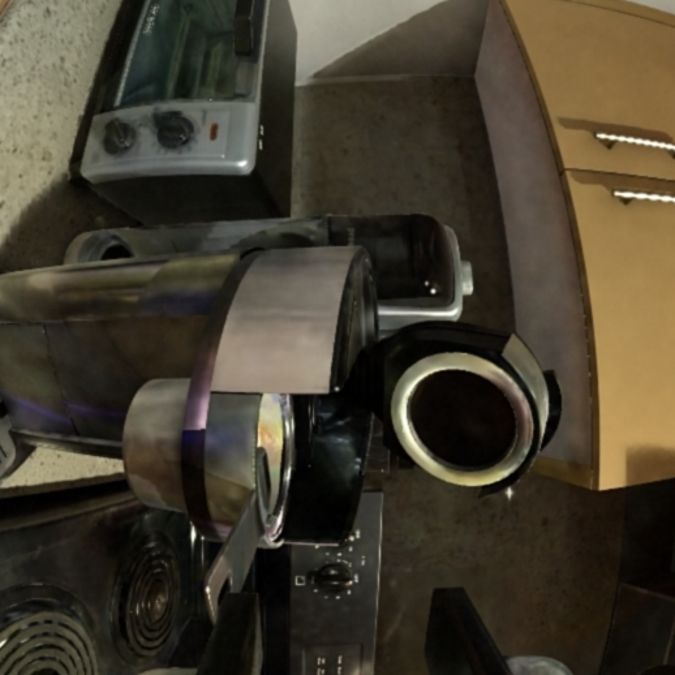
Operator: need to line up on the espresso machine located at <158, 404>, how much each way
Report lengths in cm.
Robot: 7.8 to the left / 3.7 up
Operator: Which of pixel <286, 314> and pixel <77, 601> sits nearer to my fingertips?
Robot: pixel <286, 314>
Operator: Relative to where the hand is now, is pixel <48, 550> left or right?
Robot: left
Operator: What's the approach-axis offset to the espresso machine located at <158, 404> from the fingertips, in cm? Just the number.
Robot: 10.1
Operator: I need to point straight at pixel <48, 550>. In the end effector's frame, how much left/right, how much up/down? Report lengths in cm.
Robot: 24.0 to the left / 12.0 down
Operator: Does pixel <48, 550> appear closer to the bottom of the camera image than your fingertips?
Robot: no
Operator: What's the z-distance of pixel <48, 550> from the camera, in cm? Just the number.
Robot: 29.0
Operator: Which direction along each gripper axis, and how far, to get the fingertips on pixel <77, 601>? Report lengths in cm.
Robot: 23.5 to the left / 18.6 down / 23.4 forward
